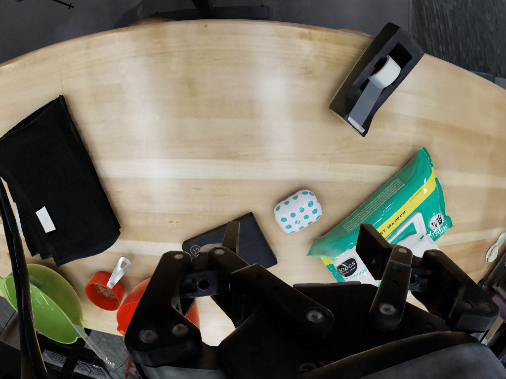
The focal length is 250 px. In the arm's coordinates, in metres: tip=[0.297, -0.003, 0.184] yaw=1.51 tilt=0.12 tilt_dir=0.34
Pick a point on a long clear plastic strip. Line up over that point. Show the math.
Long clear plastic strip: pixel (102, 357)
Going straight down, the gripper lands at: (271, 162)
Offset right in the picture ≈ -0.278 m
Offset up in the picture ≈ -0.304 m
Picture right, in the arm's axes = (cos(yaw), sin(yaw)) = (cos(1.51), sin(1.51)) = (0.061, 0.998)
Picture up, in the arm's axes = (-sin(yaw), cos(yaw)) = (-0.998, 0.061)
Move = offset right · picture right + offset up · picture up = -0.278 · (0.061, 0.998) + (-0.304) · (-0.998, 0.061) = (0.286, -0.296) m
New position = tip + move = (0.297, -0.003) + (0.286, -0.296) = (0.583, -0.299) m
Length of the move = √(0.286² + (-0.296)²) = 0.412 m
Lined up before moving (within 0.02 m)? 0.412 ≥ 0.02, so no
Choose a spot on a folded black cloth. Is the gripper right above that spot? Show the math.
Folded black cloth: pixel (53, 201)
Going straight down, the gripper lands at: (271, 162)
Offset right in the picture ≈ -0.328 m
Offset up in the picture ≈ -0.049 m
Picture right, in the arm's axes = (cos(yaw), sin(yaw)) = (cos(1.51), sin(1.51)) = (0.061, 0.998)
Picture up, in the arm's axes = (-sin(yaw), cos(yaw)) = (-0.998, 0.061)
Move = offset right · picture right + offset up · picture up = -0.328 · (0.061, 0.998) + (-0.049) · (-0.998, 0.061) = (0.029, -0.330) m
New position = tip + move = (0.297, -0.003) + (0.029, -0.330) = (0.326, -0.333) m
Length of the move = √(0.029² + (-0.330)²) = 0.331 m
Lined up (within 0.02 m)? 0.331 ≥ 0.02, so no
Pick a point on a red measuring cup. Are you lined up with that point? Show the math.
Red measuring cup: pixel (108, 304)
Going straight down, the gripper lands at: (271, 162)
Offset right in the picture ≈ -0.291 m
Offset up in the picture ≈ -0.271 m
Picture right, in the arm's axes = (cos(yaw), sin(yaw)) = (cos(1.51), sin(1.51)) = (0.061, 0.998)
Picture up, in the arm's axes = (-sin(yaw), cos(yaw)) = (-0.998, 0.061)
Move = offset right · picture right + offset up · picture up = -0.291 · (0.061, 0.998) + (-0.271) · (-0.998, 0.061) = (0.253, -0.307) m
New position = tip + move = (0.297, -0.003) + (0.253, -0.307) = (0.550, -0.310) m
Length of the move = √(0.253² + (-0.307)²) = 0.398 m
Lined up (within 0.02 m)? 0.398 ≥ 0.02, so no
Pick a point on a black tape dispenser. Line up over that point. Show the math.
Black tape dispenser: pixel (364, 96)
Going straight down, the gripper lands at: (271, 162)
Offset right in the picture ≈ 0.092 m
Offset up in the picture ≈ 0.096 m
Picture right, in the arm's axes = (cos(yaw), sin(yaw)) = (cos(1.51), sin(1.51)) = (0.061, 0.998)
Picture up, in the arm's axes = (-sin(yaw), cos(yaw)) = (-0.998, 0.061)
Move = offset right · picture right + offset up · picture up = 0.092 · (0.061, 0.998) + 0.096 · (-0.998, 0.061) = (-0.090, 0.098) m
New position = tip + move = (0.297, -0.003) + (-0.090, 0.098) = (0.207, 0.095) m
Length of the move = √((-0.090)² + 0.098²) = 0.133 m
Lined up before moving (within 0.02 m)? 0.133 ≥ 0.02, so no
